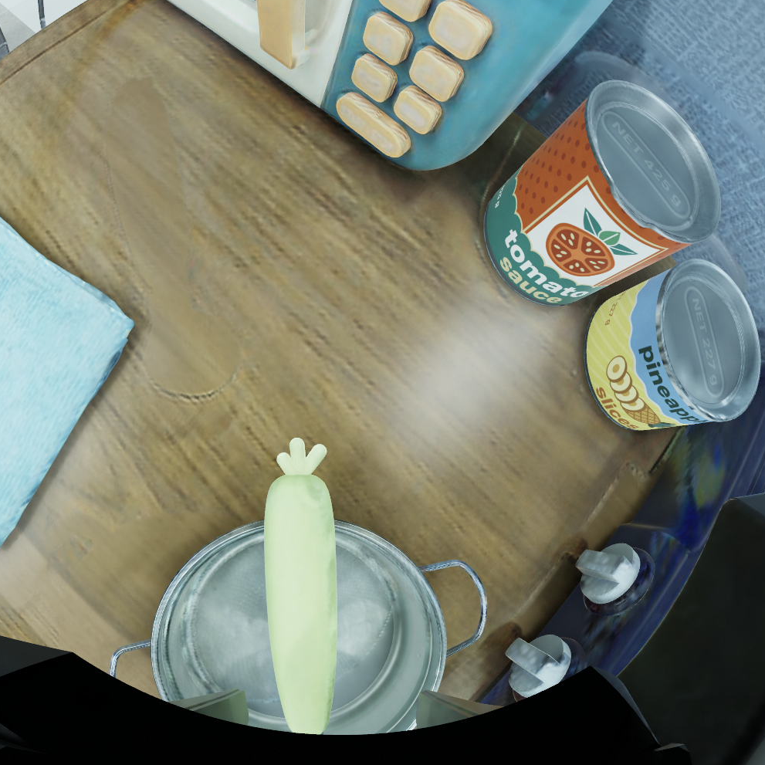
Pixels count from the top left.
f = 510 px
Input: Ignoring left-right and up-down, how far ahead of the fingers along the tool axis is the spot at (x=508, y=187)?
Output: 4.8 in more.
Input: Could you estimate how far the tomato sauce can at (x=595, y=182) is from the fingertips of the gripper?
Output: Around 6.8 in, I'd say.
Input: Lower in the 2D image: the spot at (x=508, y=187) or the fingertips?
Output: In the 2D image, the fingertips appear lower than the spot at (x=508, y=187).
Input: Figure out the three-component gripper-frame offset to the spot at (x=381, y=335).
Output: Travel 0.7 in right, 3.1 in up and 4.5 in forward.
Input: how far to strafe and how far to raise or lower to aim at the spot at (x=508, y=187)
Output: It needs 2.9 in right and 5.6 in up.
